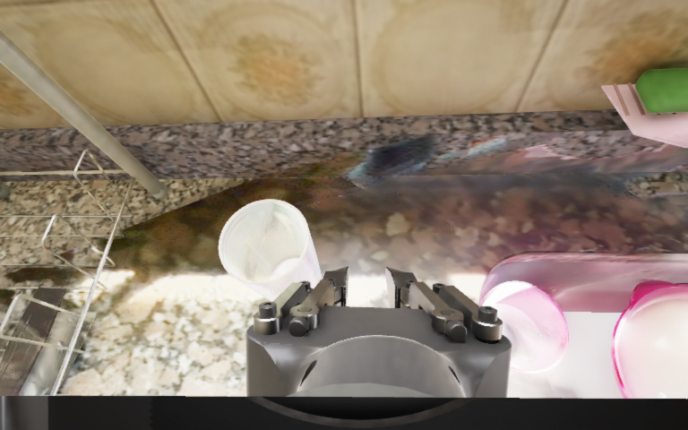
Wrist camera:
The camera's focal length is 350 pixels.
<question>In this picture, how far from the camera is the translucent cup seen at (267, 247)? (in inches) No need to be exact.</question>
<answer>Its depth is about 13 inches.</answer>
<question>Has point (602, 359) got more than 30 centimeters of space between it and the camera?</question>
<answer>Yes.</answer>
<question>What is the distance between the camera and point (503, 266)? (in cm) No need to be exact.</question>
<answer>39 centimeters, roughly.</answer>
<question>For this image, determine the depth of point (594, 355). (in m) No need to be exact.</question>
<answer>Maybe 0.42 meters.</answer>
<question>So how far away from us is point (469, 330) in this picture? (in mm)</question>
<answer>Its depth is about 130 millimeters.</answer>
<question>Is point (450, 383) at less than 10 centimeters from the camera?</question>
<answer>Yes.</answer>
